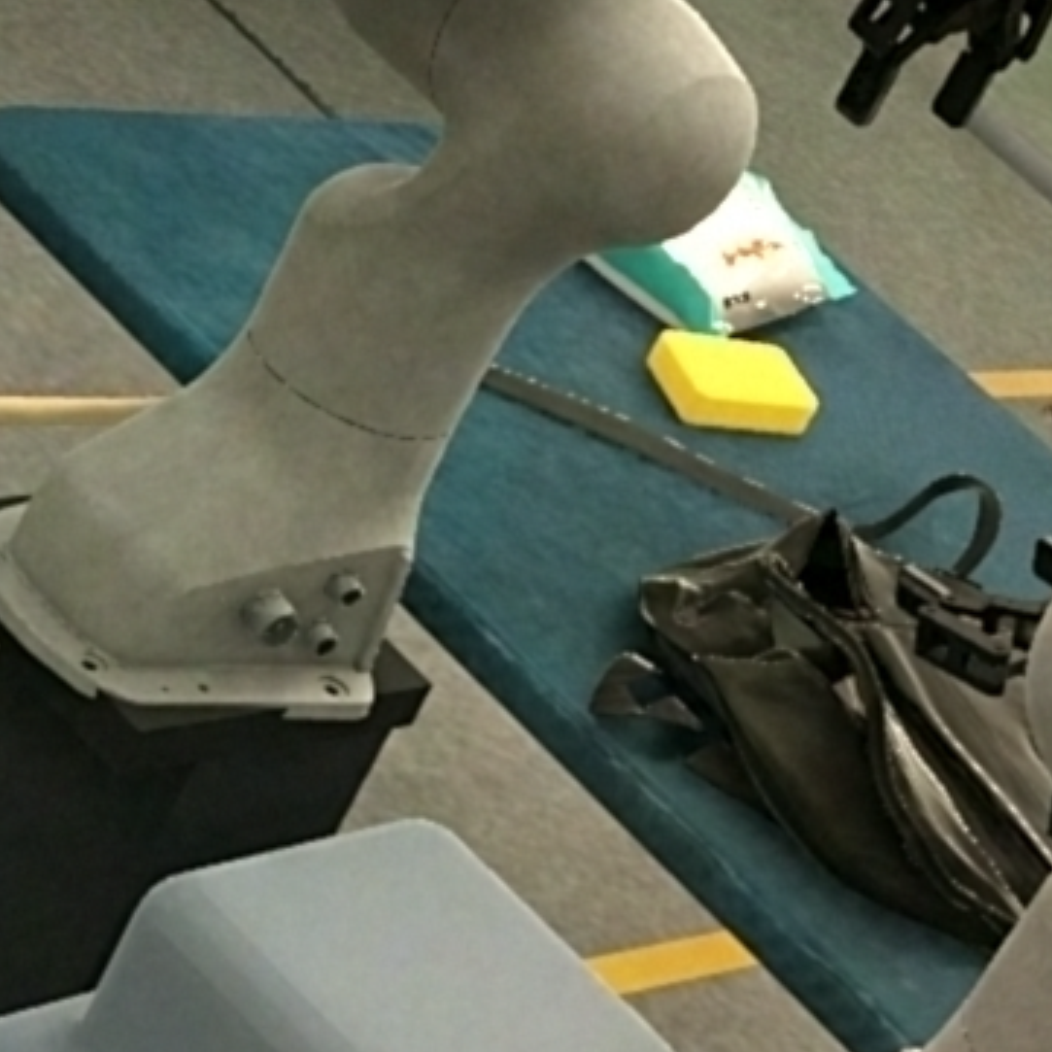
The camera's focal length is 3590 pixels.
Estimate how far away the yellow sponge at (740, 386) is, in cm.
237.1
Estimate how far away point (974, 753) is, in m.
2.028
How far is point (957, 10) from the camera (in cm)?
184.8
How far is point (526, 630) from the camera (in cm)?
195.1
